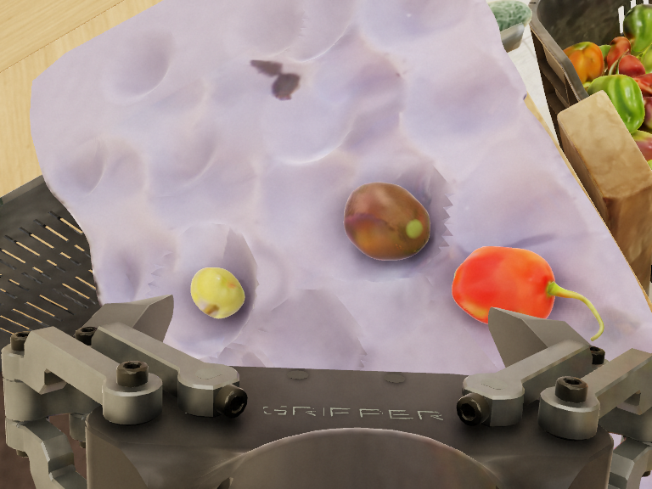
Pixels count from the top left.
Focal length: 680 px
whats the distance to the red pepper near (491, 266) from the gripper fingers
The gap between the jaw tips and the red pepper near (491, 266) is about 100 mm.
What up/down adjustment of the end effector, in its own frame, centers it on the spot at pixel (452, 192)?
The up/down offset of the spot at pixel (452, 192) from the tool axis, in the end effector's frame, is 21 mm up.
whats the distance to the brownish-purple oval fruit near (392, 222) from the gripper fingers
The gap between the jaw tips and the brownish-purple oval fruit near (392, 222) is about 112 mm.
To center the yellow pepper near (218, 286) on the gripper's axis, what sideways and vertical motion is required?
To line the gripper up with the yellow pepper near (218, 286) in its own frame, it should move 60 mm left and 37 mm down.
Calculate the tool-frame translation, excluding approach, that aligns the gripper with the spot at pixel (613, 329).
Aligning the claw with the spot at pixel (613, 329) in the tool frame takes 125 mm right and 31 mm down.
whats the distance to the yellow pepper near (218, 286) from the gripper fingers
The gap between the jaw tips and the yellow pepper near (218, 286) is about 166 mm.
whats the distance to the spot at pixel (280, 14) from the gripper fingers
The gap between the jaw tips and the spot at pixel (280, 14) is about 285 mm.
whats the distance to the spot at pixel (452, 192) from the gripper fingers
The gap between the jaw tips and the spot at pixel (452, 192) is about 139 mm.
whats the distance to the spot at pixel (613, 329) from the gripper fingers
The gap between the jaw tips and the spot at pixel (613, 329) is about 139 mm.
